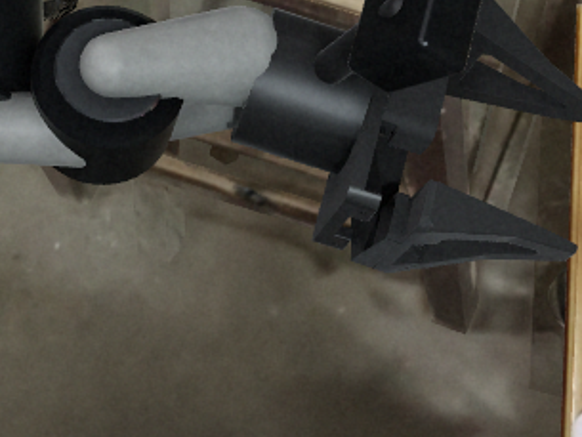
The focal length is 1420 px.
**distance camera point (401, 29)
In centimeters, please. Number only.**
48.2

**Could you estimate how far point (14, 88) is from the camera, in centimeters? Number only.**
53.6

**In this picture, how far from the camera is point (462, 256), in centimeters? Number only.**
58.4

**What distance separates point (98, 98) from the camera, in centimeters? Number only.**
52.8

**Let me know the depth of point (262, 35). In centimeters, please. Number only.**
54.6

